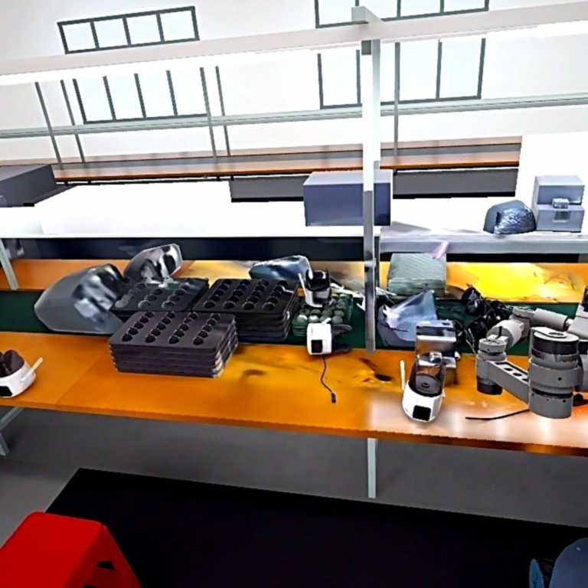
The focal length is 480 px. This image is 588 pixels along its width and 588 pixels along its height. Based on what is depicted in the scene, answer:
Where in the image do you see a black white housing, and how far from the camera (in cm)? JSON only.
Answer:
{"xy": [320, 287], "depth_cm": 196.4}

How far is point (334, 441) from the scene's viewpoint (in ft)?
7.893

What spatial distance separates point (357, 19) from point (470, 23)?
0.285 metres

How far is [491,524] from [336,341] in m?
0.972

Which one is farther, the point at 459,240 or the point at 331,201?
the point at 331,201

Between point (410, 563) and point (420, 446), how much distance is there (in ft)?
2.003

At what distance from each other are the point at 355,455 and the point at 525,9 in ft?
6.187

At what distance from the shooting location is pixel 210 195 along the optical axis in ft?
5.806

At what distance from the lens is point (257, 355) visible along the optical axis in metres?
1.800

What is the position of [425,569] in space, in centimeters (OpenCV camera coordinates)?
(48.8, 102.2, 178.5)

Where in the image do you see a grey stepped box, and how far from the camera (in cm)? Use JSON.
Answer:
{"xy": [565, 207], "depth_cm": 145.3}

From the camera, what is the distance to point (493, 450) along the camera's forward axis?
2.269 m

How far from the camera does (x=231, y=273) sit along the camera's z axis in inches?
98.74

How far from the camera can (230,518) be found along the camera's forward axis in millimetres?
2050

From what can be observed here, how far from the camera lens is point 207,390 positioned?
1.636 metres

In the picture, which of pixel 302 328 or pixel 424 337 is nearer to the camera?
pixel 424 337

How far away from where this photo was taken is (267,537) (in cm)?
195.5

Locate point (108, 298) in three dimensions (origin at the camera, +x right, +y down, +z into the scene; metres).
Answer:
(-0.785, 0.018, 2.031)

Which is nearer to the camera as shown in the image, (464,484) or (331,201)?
(331,201)
